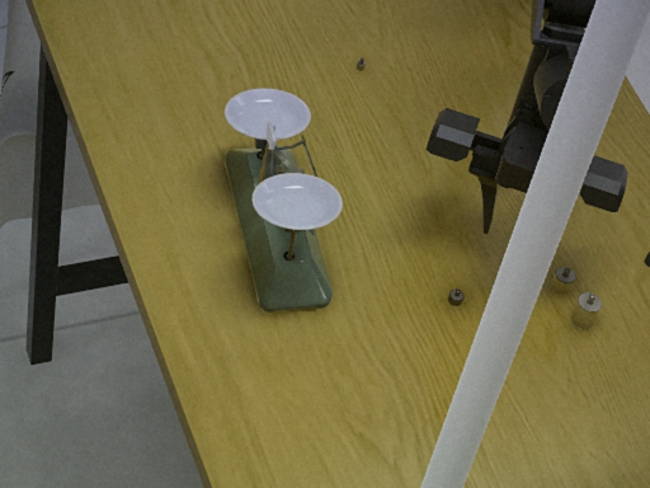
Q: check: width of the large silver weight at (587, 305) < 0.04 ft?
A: no
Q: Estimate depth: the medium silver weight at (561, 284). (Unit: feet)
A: 5.8
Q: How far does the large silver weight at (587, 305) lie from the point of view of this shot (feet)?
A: 5.7
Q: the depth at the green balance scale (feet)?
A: 5.6
